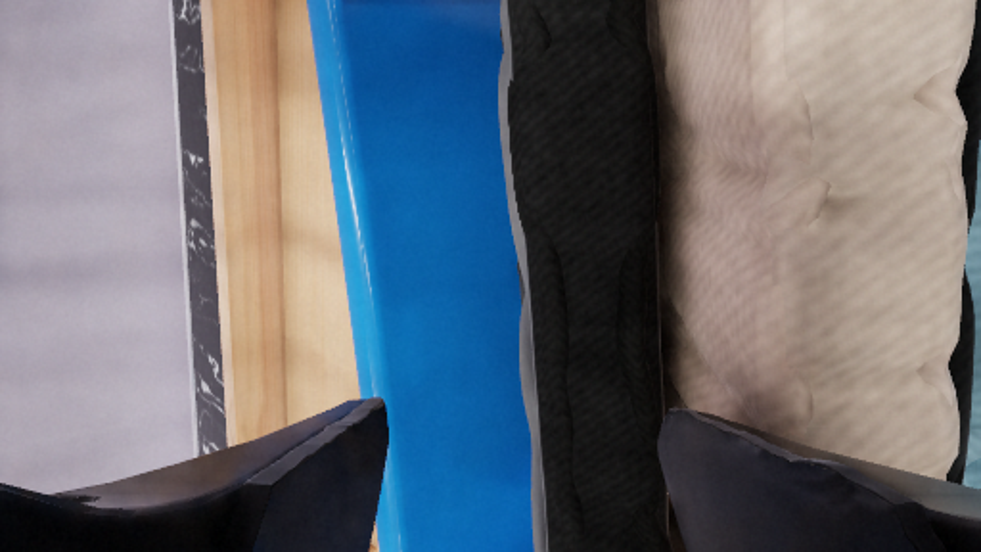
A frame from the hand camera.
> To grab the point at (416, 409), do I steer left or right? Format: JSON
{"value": "left"}
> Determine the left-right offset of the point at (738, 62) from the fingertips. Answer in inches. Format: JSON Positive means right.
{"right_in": 1.1}
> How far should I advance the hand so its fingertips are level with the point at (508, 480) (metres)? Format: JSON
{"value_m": 0.119}
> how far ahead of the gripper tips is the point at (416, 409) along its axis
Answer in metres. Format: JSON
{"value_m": 0.115}
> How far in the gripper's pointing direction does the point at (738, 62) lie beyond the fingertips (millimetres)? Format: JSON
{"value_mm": 14}
